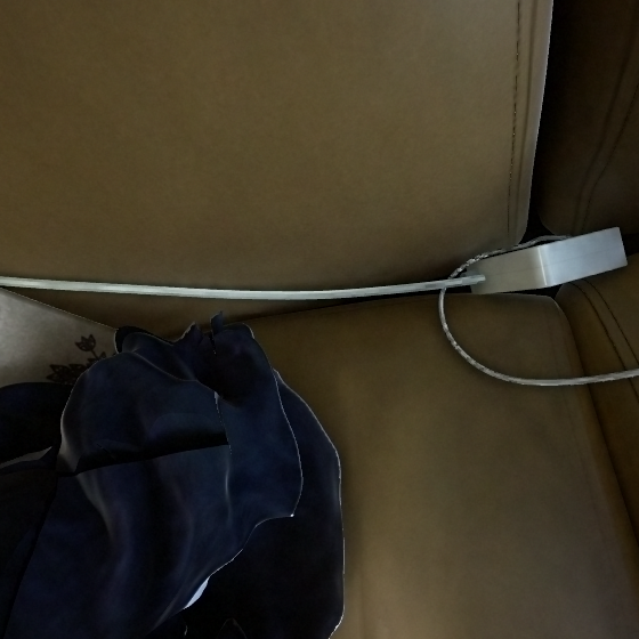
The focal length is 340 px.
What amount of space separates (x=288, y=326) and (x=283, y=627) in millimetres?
204

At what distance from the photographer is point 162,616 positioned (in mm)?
120

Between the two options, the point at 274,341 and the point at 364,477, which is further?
the point at 274,341

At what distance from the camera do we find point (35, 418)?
176 mm

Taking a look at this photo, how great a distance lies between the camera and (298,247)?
20.0 cm

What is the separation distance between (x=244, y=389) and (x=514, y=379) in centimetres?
16.3

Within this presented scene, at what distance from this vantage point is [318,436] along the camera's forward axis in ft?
0.697

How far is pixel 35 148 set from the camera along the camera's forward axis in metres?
0.138

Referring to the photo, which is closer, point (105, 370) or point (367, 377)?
point (105, 370)

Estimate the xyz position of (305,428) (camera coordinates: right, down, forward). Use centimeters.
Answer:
(-0.9, 6.5, 20.7)

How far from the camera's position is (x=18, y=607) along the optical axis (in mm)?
98

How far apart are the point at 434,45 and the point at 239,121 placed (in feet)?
0.240

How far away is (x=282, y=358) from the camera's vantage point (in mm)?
295

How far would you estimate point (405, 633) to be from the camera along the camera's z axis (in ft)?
0.646

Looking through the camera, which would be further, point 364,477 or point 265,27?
point 364,477

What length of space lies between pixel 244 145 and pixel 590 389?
0.857 ft

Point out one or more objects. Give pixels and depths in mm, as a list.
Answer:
- white power adapter [534,267]: 227 mm

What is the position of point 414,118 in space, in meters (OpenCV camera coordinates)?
(0.037, -0.080, 0.132)
